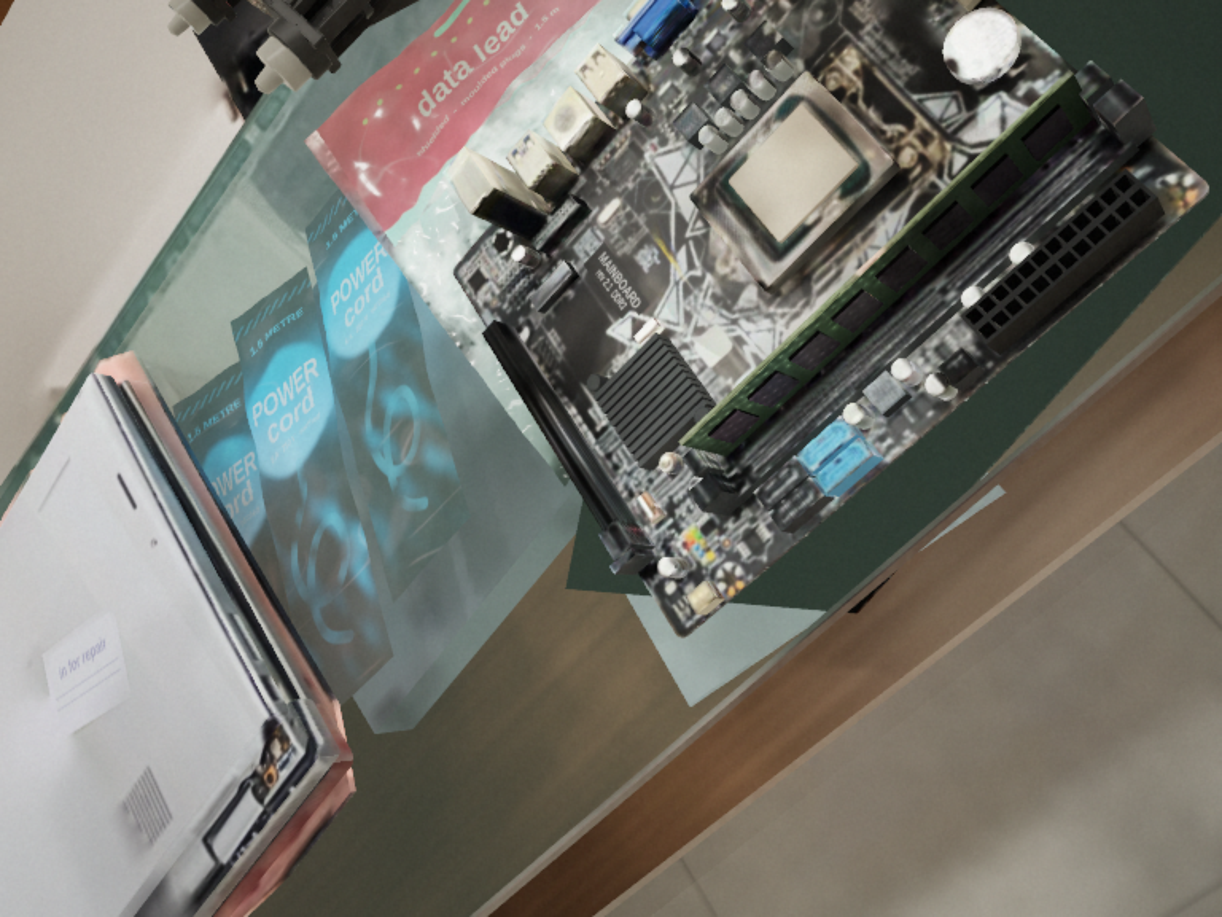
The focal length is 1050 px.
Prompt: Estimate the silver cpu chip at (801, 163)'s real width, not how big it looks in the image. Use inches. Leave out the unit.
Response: 1.2

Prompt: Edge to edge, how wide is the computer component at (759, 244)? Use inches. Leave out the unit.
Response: 2.0

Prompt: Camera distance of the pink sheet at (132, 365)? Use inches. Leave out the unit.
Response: 20.2

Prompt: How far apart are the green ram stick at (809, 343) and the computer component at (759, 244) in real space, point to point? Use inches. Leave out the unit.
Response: 1.9

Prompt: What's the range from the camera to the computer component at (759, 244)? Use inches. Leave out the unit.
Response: 12.4

